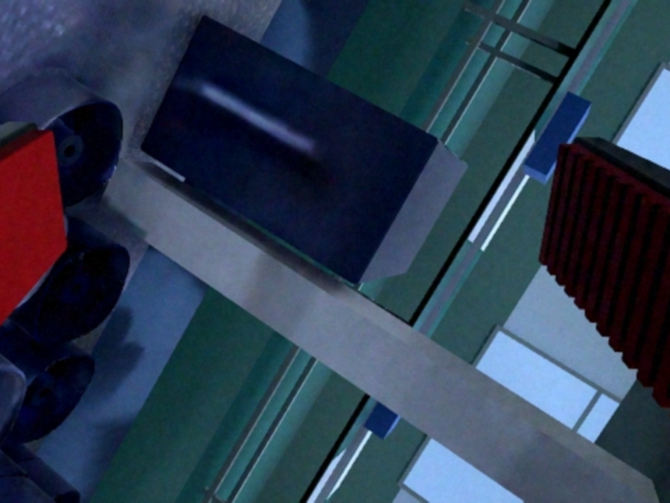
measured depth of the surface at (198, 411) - 1106 mm
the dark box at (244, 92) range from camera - 533 mm
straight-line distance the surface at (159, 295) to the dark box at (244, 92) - 318 mm
